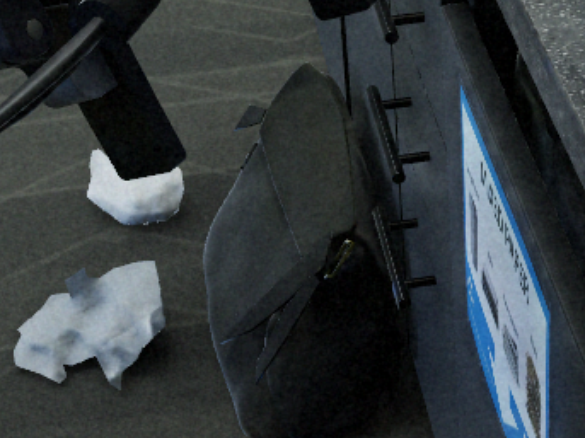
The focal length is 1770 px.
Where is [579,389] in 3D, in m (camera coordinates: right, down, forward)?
(0.165, 0.098, 1.017)

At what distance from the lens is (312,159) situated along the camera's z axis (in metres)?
1.968

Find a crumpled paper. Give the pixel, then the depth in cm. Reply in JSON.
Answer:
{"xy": [67, 329], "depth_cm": 210.5}

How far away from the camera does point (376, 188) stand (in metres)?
2.057

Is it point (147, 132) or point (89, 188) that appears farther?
point (89, 188)

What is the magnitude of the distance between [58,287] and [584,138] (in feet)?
4.767

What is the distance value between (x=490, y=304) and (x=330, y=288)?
591 millimetres

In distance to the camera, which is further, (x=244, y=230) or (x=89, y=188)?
(x=89, y=188)

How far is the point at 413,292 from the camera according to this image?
6.000ft

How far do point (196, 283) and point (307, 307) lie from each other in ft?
1.204

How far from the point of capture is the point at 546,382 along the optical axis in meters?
1.107

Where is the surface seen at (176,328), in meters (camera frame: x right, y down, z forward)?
(-0.141, 0.133, 2.154)

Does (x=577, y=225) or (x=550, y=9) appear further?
(x=577, y=225)

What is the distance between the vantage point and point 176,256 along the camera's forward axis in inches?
89.61

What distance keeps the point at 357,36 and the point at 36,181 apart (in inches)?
24.26

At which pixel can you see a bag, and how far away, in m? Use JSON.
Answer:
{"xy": [328, 311], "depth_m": 1.879}

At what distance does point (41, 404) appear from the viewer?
6.738 ft

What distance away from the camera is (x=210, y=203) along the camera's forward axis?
7.787 feet

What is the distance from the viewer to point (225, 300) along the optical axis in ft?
6.791
